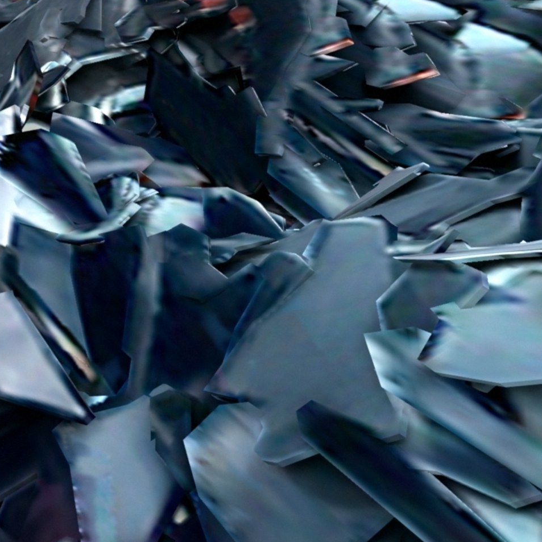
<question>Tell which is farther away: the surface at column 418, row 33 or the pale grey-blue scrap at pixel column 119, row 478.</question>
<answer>surface at column 418, row 33</answer>
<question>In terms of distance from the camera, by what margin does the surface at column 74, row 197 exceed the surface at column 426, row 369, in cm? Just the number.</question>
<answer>8.3</answer>
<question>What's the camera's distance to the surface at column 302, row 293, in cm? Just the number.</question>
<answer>36.6</answer>
